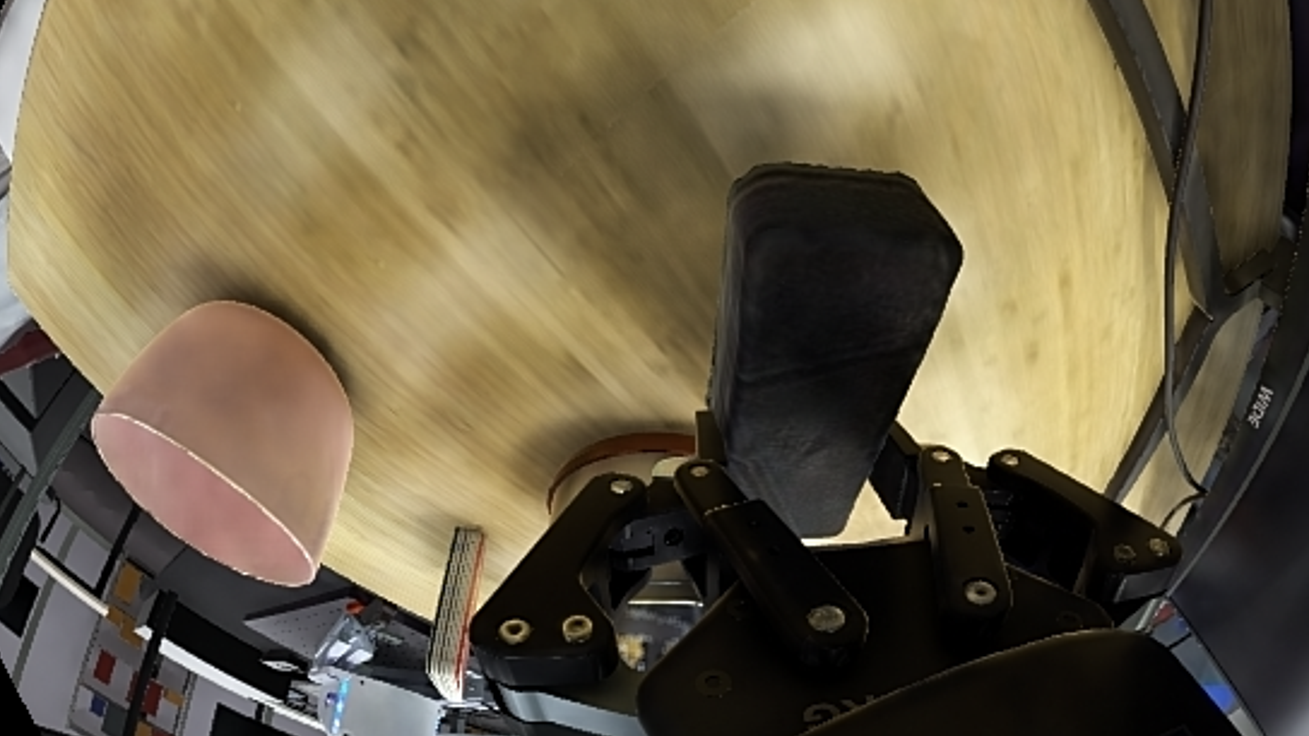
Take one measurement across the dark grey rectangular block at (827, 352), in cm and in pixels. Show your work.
Real size ~ 5.4 cm
Edge pixels: (714, 340), (921, 362)
Apparent size = sqrt((921 - 714)**2 + (362 - 340)**2) = 208 px
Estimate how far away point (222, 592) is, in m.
0.509
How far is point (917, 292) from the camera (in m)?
0.109
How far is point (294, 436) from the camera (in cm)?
16.4
